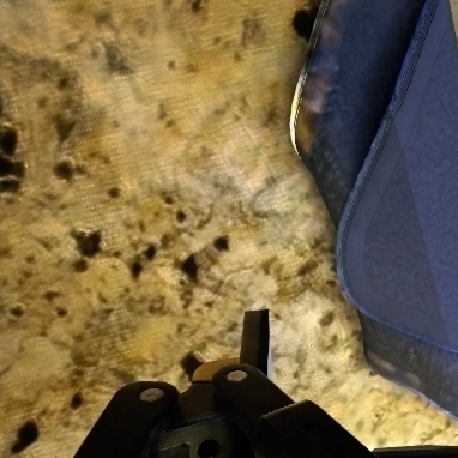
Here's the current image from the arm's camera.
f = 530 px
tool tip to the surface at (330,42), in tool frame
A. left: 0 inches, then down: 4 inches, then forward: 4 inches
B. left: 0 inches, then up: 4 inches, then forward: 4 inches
B.
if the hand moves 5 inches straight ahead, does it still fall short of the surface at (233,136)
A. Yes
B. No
B.
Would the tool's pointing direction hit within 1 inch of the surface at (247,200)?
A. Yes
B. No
B.
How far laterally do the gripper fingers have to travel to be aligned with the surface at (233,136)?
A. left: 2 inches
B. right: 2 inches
A.
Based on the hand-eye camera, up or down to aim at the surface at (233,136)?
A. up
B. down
A.
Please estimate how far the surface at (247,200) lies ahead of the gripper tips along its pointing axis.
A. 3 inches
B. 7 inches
A.
